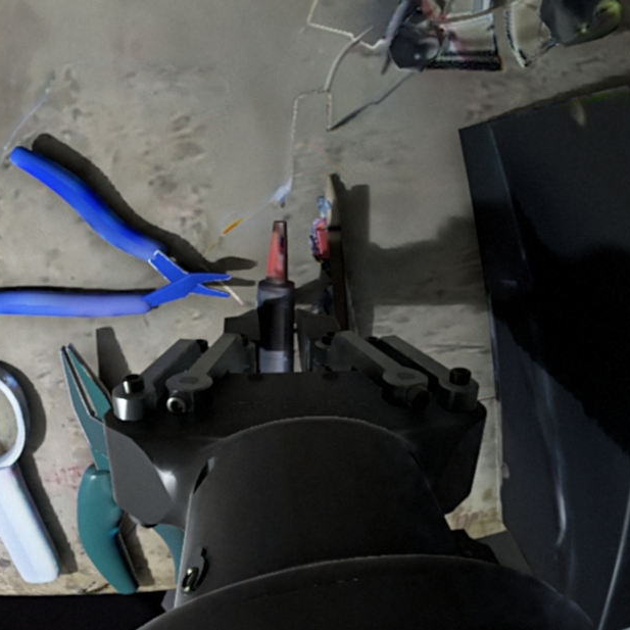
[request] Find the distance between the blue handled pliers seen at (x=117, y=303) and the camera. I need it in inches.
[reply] 9.2 in from the camera.
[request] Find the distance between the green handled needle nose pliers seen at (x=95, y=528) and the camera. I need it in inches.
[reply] 10.0 in from the camera.
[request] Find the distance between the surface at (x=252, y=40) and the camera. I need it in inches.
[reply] 8.8 in from the camera.
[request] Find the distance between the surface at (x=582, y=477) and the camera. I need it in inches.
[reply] 7.4 in from the camera.
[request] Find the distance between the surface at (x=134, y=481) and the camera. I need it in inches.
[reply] 4.5 in from the camera.
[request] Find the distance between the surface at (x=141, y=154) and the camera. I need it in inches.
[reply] 9.0 in from the camera.
